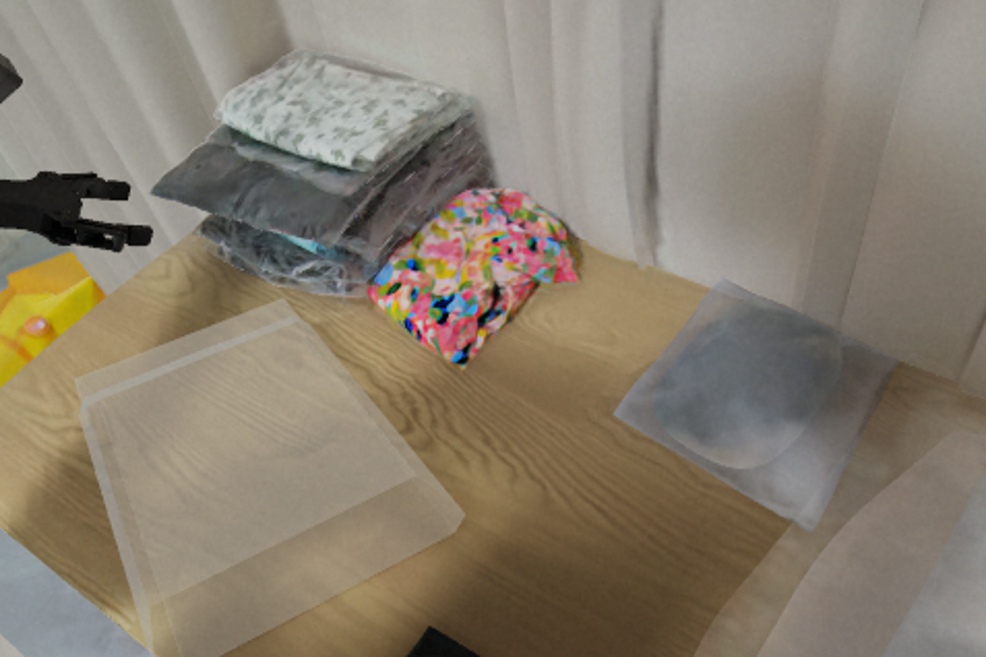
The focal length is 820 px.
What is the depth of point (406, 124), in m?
0.882
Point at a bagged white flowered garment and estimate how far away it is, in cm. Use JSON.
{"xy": [300, 87], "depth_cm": 96.3}
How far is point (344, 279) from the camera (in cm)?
91.1
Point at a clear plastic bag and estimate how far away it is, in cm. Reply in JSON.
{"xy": [265, 453], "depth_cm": 76.5}
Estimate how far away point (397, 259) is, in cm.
93.1
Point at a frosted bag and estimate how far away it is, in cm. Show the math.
Location: (782, 366)
Edges: (667, 345), (855, 446)
Size in the image = sqrt((855 - 667)^2 + (446 - 345)^2) = 213 px
True size: about 20.5 cm
Distance from the camera = focal length * true size / size in the image = 820 * 20.5 / 213 = 78.9 cm
